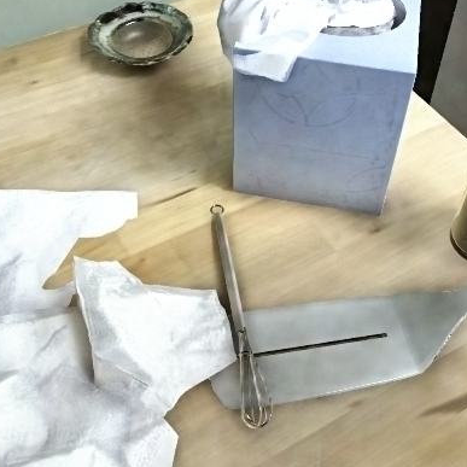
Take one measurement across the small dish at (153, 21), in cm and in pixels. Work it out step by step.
Physical size ≈ 9.2 cm
Edge pixels: (88, 33), (194, 33)
Size in the image = 194 - 88 = 106 px
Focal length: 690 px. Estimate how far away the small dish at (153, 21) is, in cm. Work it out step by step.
Depth = focal length · physical size / size in the image = 690 · 9.2 / 106 = 59.9 cm
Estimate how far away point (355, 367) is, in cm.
42.2
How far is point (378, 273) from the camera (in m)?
0.472
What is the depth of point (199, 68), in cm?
61.6
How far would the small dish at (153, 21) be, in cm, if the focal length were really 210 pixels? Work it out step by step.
Depth = focal length · physical size / size in the image = 210 · 9.2 / 106 = 18.2 cm
